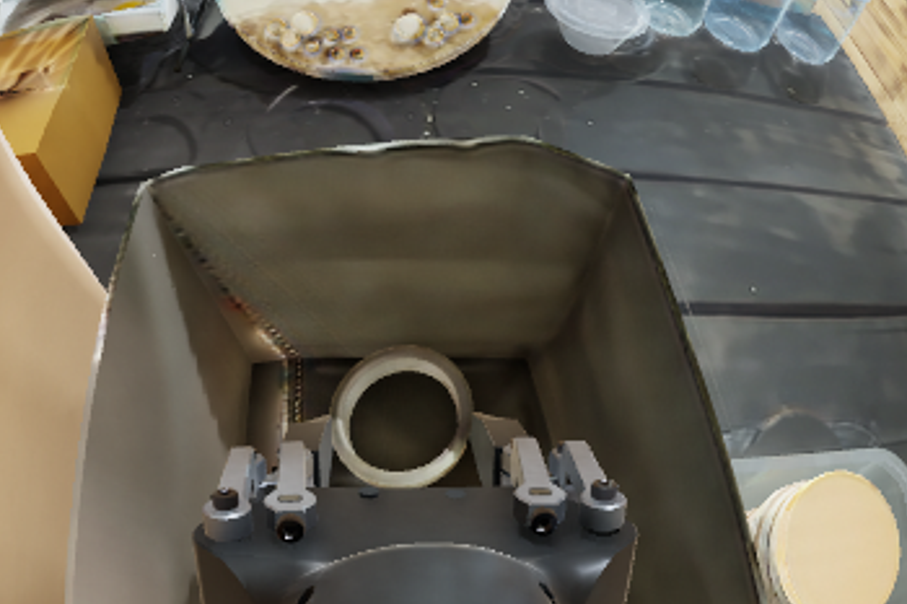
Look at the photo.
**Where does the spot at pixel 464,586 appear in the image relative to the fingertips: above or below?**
below

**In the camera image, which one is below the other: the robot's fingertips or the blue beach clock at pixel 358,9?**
the robot's fingertips

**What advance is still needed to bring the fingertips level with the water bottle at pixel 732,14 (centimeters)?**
15.7

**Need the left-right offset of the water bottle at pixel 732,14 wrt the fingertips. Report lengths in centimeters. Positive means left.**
-23.8

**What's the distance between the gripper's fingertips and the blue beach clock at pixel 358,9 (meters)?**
0.249

